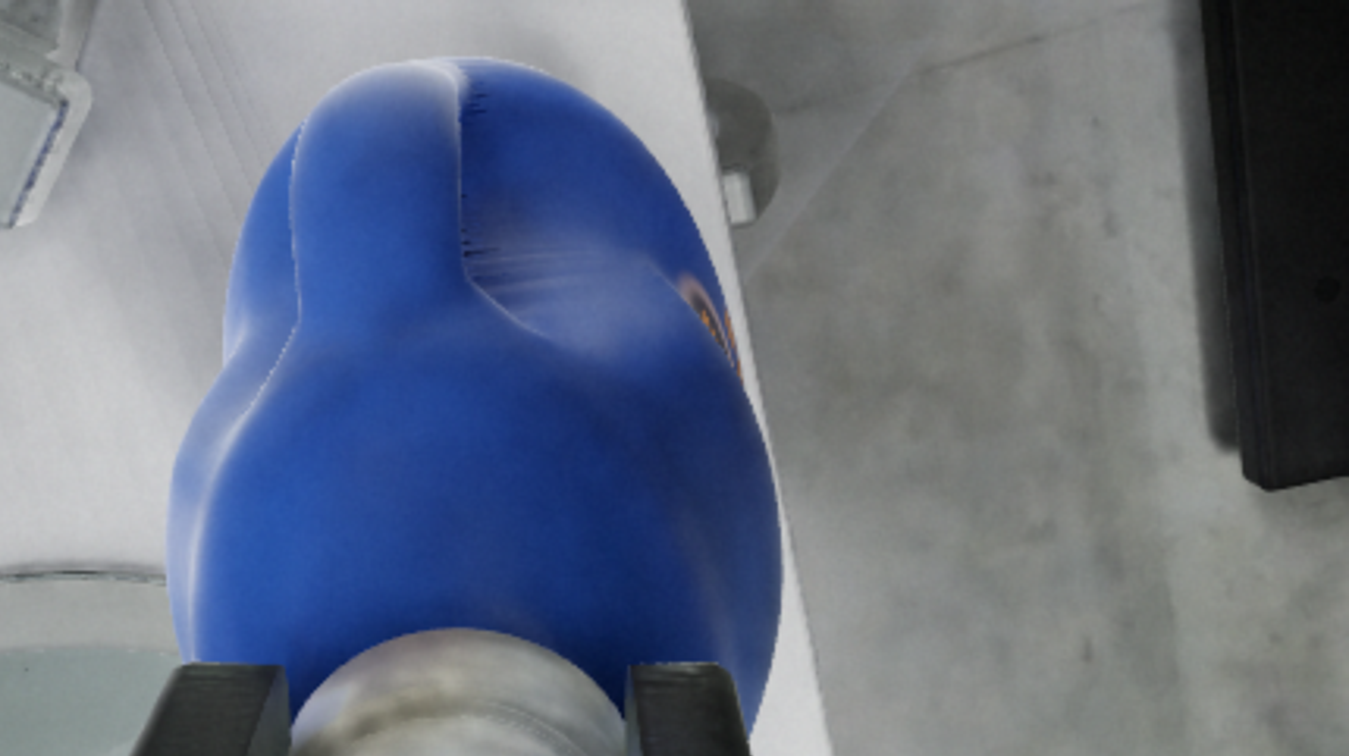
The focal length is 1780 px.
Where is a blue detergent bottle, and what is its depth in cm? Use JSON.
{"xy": [490, 337], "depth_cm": 12.6}
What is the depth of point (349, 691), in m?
0.114
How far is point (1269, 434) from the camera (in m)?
0.677
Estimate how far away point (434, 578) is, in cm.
11.9
